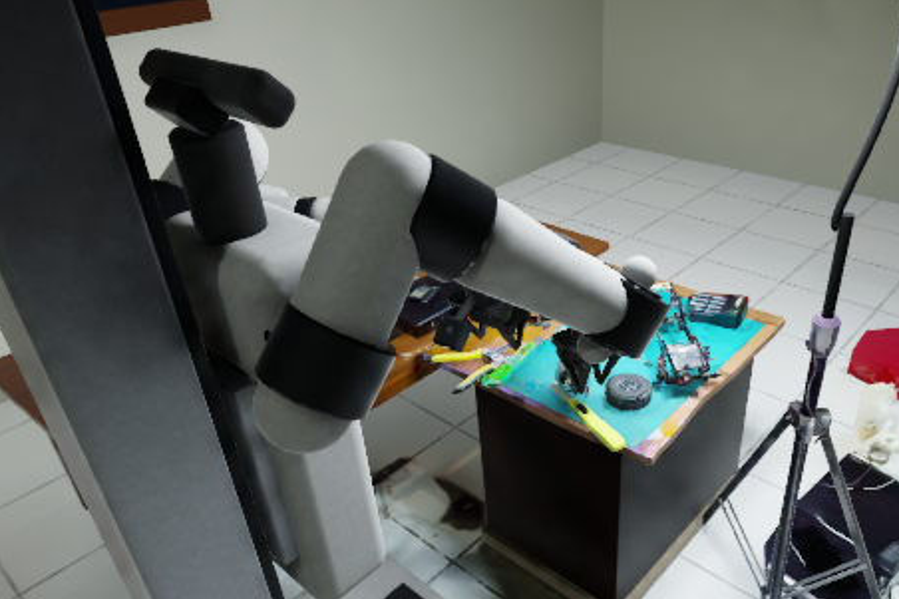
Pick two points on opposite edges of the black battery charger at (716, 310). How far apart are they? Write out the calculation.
Real size ≈ 11.2 cm
Edges: (686, 308), (747, 313)
Size in the image = √((747 − 686)² + (313 − 308)²) = 61 px
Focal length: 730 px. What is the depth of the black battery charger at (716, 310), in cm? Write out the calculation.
Distance = focal length × real size ÷ size in the image = 730 × 11.2 ÷ 61 = 134.0 cm
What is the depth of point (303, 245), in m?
0.614
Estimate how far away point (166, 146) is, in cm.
210.0
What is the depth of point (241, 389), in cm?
63.8
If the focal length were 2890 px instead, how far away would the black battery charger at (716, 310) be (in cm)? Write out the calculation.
Distance = focal length × real size ÷ size in the image = 2890 × 11.2 ÷ 61 = 530.6 cm
